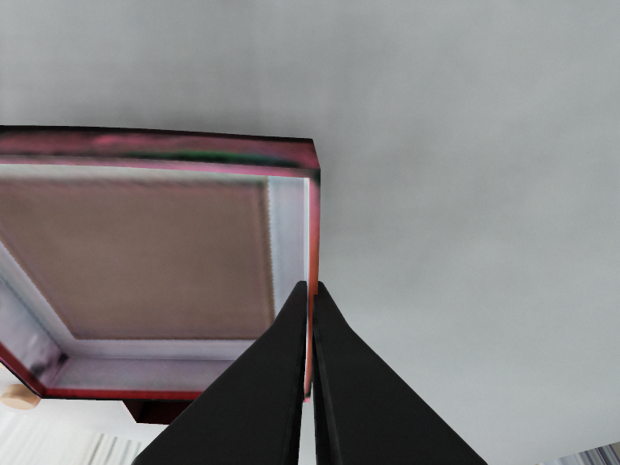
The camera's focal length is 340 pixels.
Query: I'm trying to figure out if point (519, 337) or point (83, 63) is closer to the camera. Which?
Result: That's point (83, 63).
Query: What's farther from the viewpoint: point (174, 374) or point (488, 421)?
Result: Point (488, 421) is the farther one.
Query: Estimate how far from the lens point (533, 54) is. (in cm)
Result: Roughly 10.9 cm.
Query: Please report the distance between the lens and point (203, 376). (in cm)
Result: 15.4 cm or so.
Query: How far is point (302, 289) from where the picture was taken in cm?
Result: Close to 10.5 cm.
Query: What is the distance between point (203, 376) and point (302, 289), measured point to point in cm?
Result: About 8.3 cm apart.
